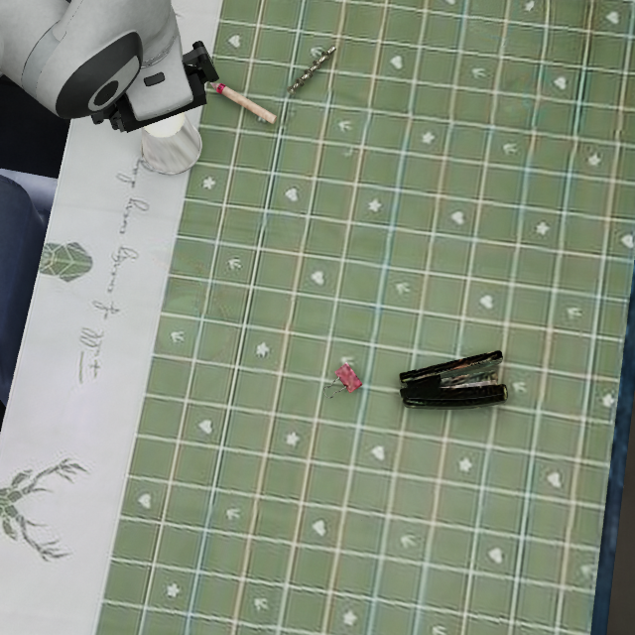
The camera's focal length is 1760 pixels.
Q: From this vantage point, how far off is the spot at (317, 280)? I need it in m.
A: 2.04 m
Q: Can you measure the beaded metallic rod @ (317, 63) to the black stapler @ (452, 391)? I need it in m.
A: 0.44 m
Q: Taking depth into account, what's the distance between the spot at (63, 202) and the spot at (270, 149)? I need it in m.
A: 0.25 m
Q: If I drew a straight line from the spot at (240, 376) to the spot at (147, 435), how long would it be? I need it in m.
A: 0.12 m
